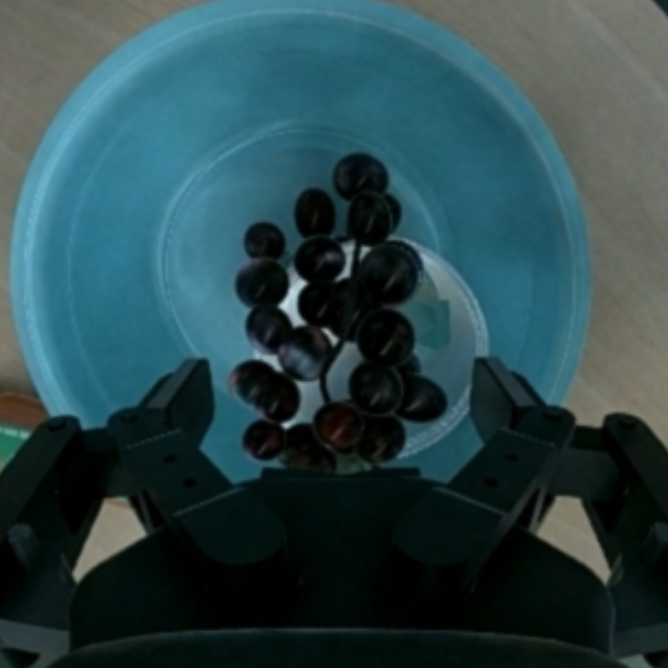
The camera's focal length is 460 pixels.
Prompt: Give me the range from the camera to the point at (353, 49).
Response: roughly 14.0 cm

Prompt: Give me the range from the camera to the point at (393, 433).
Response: roughly 16.1 cm

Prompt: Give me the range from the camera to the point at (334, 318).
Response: roughly 15.0 cm

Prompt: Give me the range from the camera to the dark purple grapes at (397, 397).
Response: roughly 14.3 cm

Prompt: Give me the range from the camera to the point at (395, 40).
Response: roughly 12.6 cm

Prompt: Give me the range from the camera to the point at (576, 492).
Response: roughly 9.7 cm

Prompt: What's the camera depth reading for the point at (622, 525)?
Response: roughly 7.8 cm

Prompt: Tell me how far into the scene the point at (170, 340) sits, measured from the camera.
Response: roughly 23.6 cm

